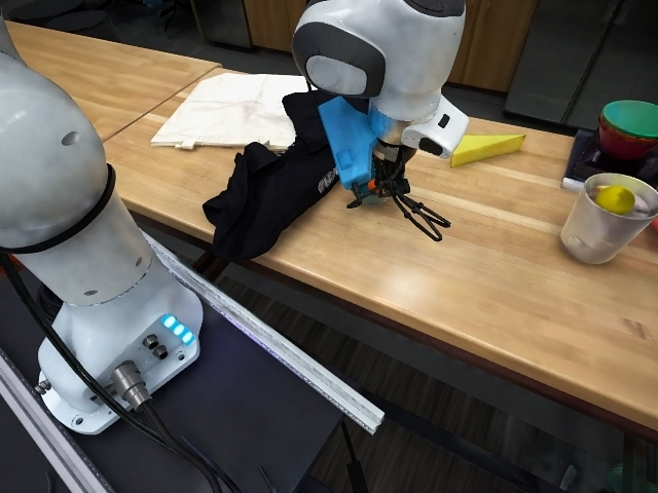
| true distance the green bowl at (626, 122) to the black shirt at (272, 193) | 709 millimeters |
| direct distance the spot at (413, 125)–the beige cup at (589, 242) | 357 millimeters |
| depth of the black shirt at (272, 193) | 728 millimeters |
